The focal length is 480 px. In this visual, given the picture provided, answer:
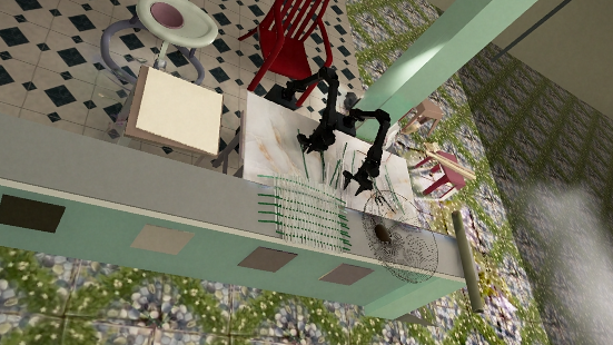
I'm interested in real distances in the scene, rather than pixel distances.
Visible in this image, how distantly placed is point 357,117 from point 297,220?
3.130ft

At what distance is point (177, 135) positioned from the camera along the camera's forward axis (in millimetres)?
2276

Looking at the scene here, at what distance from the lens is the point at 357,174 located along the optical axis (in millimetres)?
2619

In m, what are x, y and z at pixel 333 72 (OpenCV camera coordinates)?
(0.141, -0.524, 2.505)

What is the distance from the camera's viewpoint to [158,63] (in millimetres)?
2749

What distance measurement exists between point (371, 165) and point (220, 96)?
89.0cm

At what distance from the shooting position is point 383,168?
9.858 ft

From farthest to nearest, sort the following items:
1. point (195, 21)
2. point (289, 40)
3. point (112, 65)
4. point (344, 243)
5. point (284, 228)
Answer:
point (289, 40), point (195, 21), point (112, 65), point (344, 243), point (284, 228)

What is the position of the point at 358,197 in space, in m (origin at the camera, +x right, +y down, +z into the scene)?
(0.297, 0.142, 2.719)

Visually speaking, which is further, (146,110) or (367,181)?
(367,181)

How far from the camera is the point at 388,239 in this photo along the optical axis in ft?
8.111

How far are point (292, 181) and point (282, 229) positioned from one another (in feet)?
0.925

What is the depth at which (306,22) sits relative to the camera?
3572mm

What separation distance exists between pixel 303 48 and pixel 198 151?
1.659m

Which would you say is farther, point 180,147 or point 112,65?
point 112,65

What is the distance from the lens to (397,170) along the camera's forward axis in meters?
3.085

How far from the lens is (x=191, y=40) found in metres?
2.813

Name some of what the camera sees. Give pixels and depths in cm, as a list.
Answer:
- red armchair (286, 55): 349.2 cm
- cream rectangular panel (178, 110): 235.7 cm
- woven mat (332, 240): 225.5 cm
- fan guard (382, 236): 245.5 cm
- red stool (453, 176): 409.3 cm
- round white seat (166, 8): 289.8 cm
